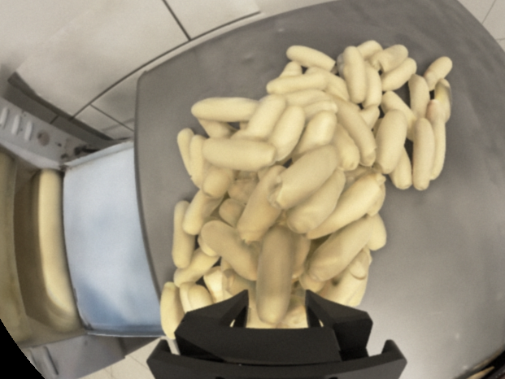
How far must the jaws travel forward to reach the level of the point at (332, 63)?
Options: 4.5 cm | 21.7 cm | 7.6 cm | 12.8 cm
12.8 cm
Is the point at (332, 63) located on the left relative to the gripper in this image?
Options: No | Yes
No
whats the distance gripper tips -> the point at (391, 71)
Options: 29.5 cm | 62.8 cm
29.5 cm
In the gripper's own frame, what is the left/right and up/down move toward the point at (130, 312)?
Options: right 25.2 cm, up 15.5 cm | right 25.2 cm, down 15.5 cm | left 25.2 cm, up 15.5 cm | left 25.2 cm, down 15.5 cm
left 25.2 cm, down 15.5 cm
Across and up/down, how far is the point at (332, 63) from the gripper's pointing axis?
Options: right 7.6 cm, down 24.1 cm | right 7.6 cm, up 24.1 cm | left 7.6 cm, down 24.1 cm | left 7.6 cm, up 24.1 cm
right 7.6 cm, up 24.1 cm
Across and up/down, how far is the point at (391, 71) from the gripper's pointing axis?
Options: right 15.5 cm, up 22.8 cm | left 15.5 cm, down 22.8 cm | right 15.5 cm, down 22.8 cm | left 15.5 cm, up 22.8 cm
right 15.5 cm, up 22.8 cm
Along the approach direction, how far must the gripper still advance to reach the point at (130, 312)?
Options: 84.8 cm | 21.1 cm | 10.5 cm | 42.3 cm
10.5 cm
